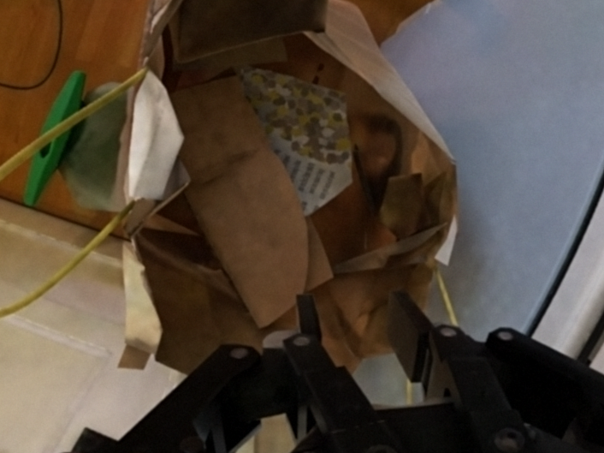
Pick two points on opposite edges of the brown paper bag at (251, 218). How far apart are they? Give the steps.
Physical span ≈ 19.7 cm
Edge pixels: (188, 88), (294, 304)
Span in pixels = sqrt((294 - 188)^2 + (304 - 88)^2) = 241 px
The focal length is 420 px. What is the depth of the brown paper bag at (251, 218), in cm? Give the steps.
Depth = focal length * physical span / span in pixels = 420 * 19.7 / 241 = 34.3 cm
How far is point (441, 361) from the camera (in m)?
0.108
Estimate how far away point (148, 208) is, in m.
0.177
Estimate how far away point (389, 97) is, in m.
0.207
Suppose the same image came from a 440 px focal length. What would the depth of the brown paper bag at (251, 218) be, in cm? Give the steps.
Depth = focal length * physical span / span in pixels = 440 * 19.7 / 241 = 36.0 cm
